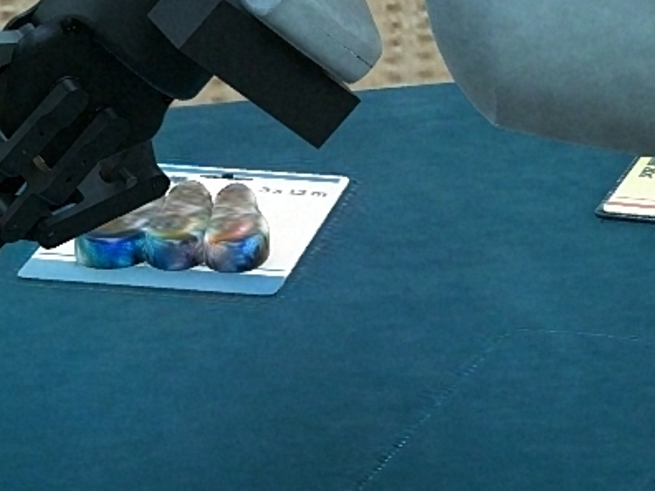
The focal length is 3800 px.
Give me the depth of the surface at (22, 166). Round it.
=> It's roughly 1.5 m from the lens.
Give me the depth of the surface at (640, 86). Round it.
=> It's roughly 1.1 m from the lens.
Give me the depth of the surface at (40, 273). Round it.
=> It's roughly 1.8 m from the lens.
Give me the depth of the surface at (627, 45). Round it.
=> It's roughly 1.1 m from the lens.
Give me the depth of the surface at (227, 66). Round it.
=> It's roughly 1.4 m from the lens.
